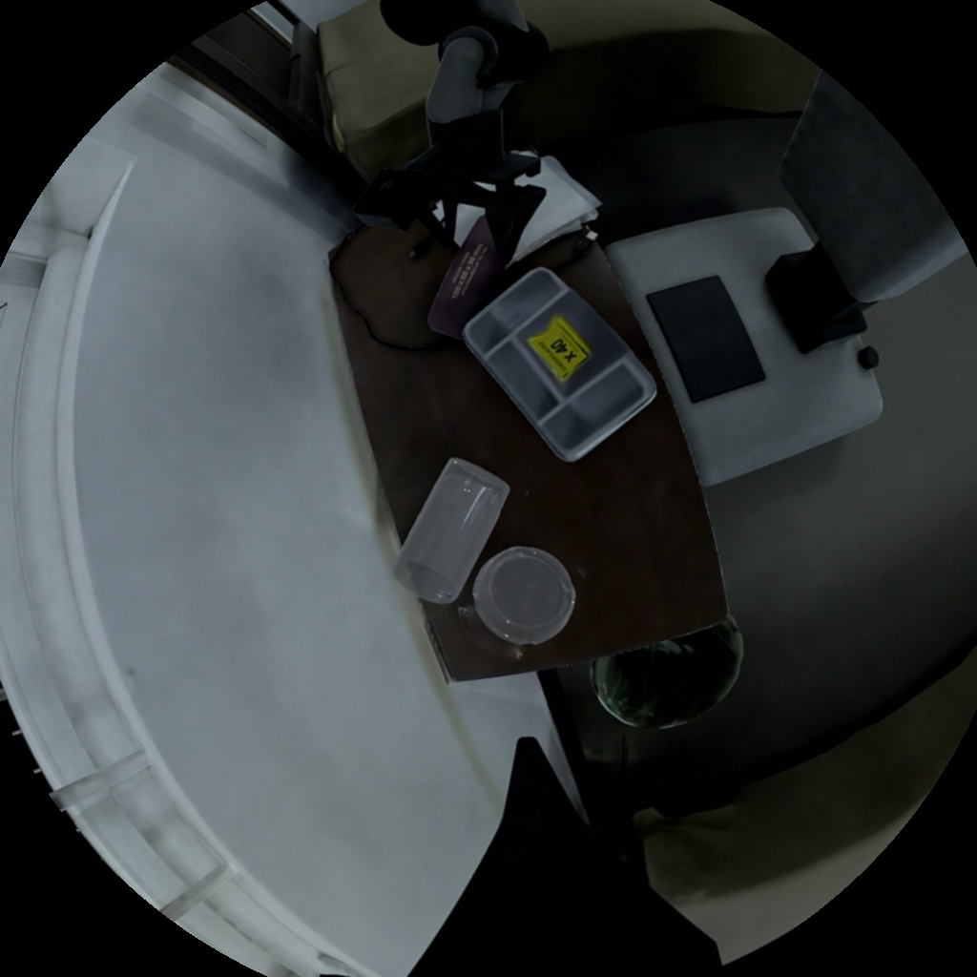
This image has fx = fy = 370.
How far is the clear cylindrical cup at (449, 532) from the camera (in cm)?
33.9
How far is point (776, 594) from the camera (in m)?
0.638
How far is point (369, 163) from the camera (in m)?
0.360
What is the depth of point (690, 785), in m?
0.701
